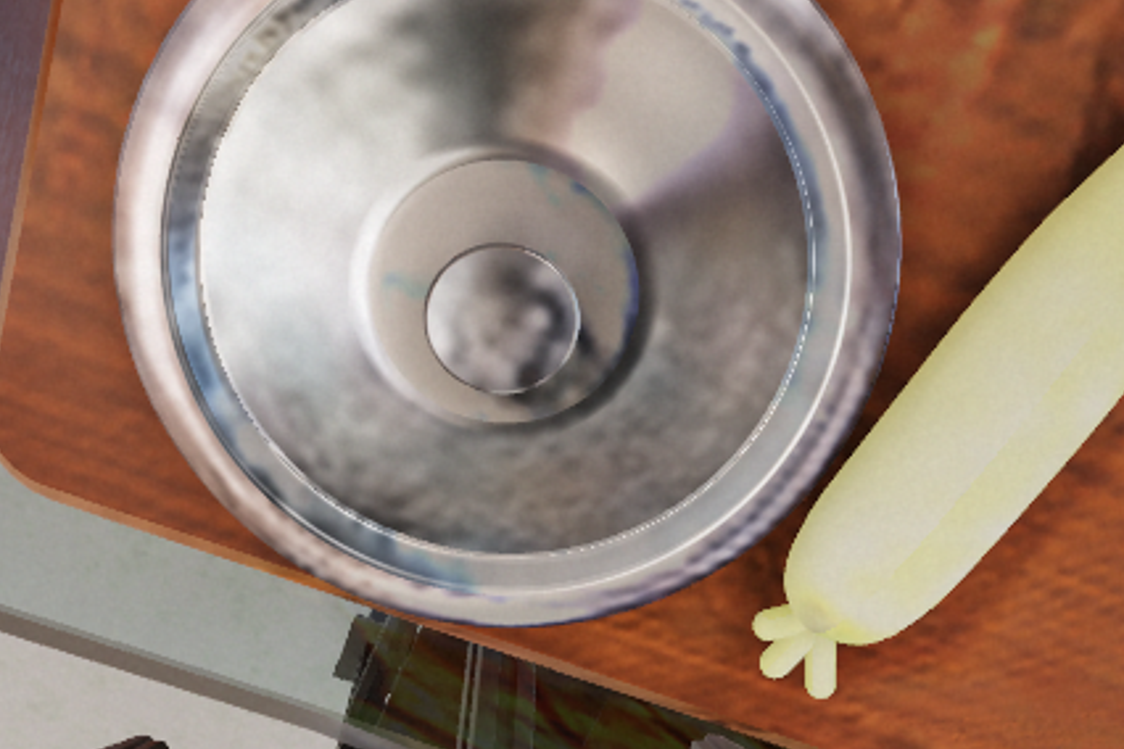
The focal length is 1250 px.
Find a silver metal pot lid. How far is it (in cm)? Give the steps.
Location: (484, 296)
Edges: (113, 275), (899, 275)
Apparent size = 899 - 113 = 786 px
Physical size ≈ 10.1 cm
Distance = focal length * physical size / apparent size = 1250 * 10.1 / 786 = 16.1 cm
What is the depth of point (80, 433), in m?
0.178
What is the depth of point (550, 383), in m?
0.168
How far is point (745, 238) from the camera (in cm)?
16.0
